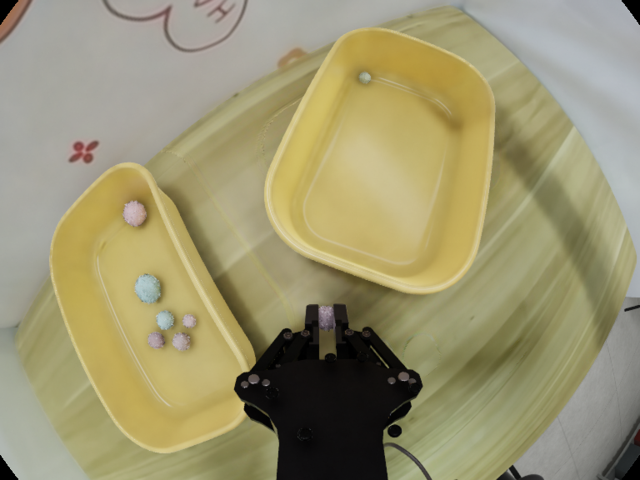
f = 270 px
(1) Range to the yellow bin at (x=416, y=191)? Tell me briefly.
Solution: Around 0.248 metres.
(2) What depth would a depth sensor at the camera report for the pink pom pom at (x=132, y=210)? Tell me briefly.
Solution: I'd estimate 0.223 metres.
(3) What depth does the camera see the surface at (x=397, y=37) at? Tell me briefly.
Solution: The depth is 0.212 metres.
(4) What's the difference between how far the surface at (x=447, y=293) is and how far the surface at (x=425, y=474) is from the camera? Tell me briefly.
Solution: Just about 0.111 metres.
